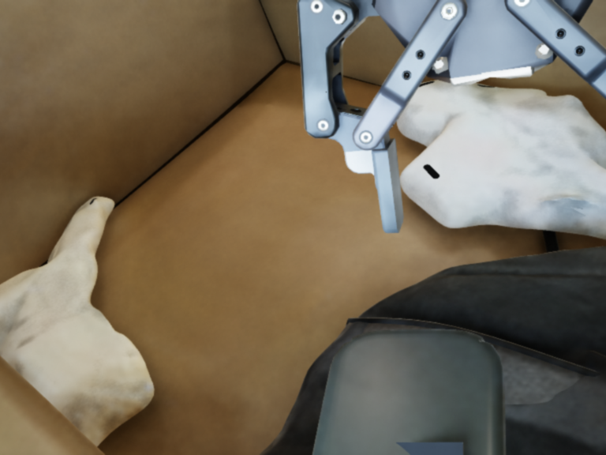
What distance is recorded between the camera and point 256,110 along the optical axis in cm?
84.8

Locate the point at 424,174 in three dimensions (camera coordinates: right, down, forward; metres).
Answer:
(0.109, -0.047, 0.594)

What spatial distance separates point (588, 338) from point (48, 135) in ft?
1.851

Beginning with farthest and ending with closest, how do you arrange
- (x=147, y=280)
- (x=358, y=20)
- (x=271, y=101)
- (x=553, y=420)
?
(x=271, y=101) → (x=147, y=280) → (x=553, y=420) → (x=358, y=20)

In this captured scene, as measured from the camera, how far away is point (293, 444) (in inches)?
16.06

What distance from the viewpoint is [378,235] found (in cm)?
61.2

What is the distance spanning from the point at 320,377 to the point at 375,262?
17.6 cm

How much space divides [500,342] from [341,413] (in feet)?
0.785

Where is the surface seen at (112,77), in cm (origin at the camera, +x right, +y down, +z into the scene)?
(-21.6, -17.0, 74.4)

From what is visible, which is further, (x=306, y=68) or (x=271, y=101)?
(x=271, y=101)

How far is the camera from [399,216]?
0.960 ft

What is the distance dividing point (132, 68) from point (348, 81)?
277 millimetres

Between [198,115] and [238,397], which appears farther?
[198,115]

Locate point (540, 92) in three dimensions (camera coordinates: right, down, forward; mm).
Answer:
(234, -133, 660)

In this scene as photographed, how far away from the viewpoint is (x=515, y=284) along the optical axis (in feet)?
1.440

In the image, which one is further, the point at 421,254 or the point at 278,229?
the point at 278,229

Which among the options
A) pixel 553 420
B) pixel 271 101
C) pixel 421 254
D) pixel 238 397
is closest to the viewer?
pixel 553 420

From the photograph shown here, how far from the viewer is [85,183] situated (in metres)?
0.759

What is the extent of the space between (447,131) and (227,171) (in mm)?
253

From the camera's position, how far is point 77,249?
661 mm

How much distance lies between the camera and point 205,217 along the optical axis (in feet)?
2.279

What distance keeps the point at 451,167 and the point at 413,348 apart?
0.413 metres

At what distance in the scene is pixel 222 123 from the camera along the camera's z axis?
0.859 m
